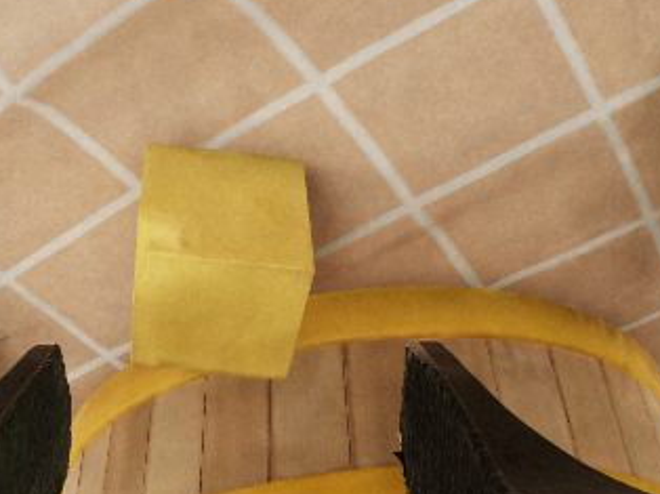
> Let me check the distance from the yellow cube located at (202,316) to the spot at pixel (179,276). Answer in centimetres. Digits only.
1.1
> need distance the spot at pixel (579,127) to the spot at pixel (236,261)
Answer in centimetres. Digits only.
8.1
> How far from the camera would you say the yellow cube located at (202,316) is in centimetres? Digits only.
16.3
